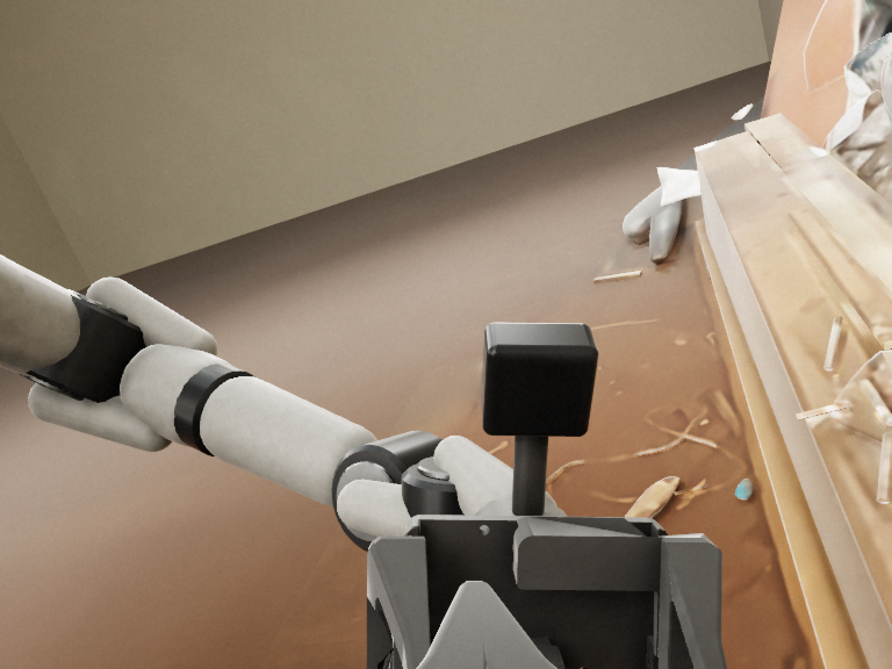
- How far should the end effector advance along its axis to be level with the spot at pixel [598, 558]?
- 0.118 m
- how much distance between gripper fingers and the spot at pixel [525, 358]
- 0.147 m
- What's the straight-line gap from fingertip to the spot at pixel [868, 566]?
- 0.258 m
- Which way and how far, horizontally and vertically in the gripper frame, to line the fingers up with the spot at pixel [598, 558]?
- 0.050 m right and 0.074 m down
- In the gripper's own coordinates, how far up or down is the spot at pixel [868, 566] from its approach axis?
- 0.106 m down
